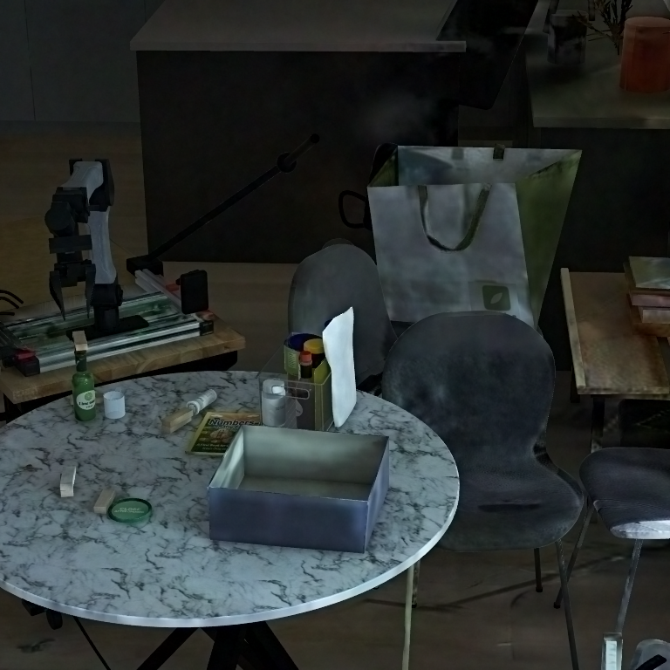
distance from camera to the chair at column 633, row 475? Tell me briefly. The chair at column 633, row 475 sits about 3.85 m away.
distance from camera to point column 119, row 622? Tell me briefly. Point column 119, row 622 sits about 2.83 m away.
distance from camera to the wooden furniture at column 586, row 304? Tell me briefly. The wooden furniture at column 586, row 304 sits about 4.89 m away.
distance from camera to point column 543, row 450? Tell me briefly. Point column 543, row 450 sits about 3.96 m away.
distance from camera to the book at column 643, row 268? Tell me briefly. The book at column 643, row 268 sits about 4.72 m away.
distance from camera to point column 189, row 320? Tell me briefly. Point column 189, row 320 sits about 4.03 m away.
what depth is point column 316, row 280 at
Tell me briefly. Its depth is about 4.28 m.
